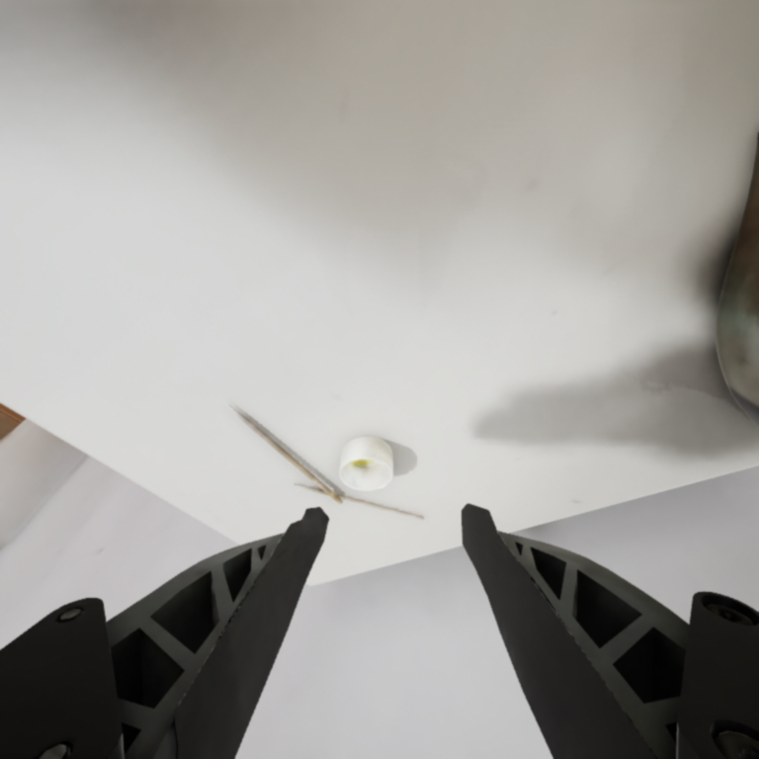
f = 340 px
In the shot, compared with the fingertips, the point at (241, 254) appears higher.
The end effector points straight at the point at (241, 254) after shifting 0.057 m left and 0.097 m up.
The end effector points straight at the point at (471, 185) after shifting 0.031 m right and 0.117 m up.
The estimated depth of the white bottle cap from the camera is 0.212 m.
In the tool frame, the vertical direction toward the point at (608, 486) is down.
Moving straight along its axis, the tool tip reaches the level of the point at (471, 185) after 0.010 m.
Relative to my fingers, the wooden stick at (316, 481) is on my left.
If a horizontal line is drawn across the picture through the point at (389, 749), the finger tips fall above it.
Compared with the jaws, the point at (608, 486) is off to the right.
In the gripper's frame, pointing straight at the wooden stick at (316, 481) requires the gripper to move down.
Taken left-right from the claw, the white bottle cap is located 0.007 m left.
